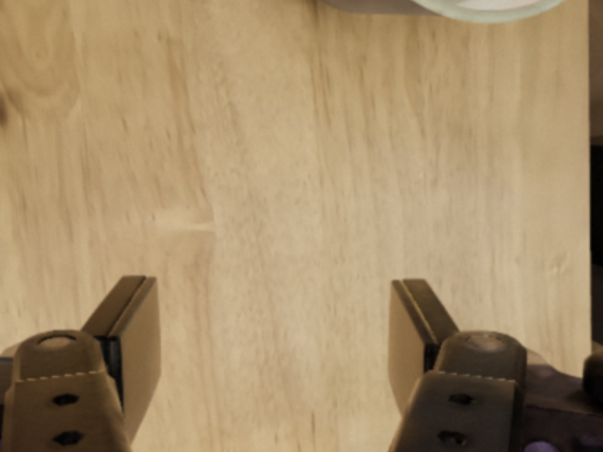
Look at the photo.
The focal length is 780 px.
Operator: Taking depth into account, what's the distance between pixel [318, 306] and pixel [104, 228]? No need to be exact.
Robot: 11 cm
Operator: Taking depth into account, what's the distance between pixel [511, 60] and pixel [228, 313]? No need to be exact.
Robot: 18 cm
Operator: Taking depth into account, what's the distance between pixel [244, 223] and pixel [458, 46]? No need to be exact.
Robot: 13 cm
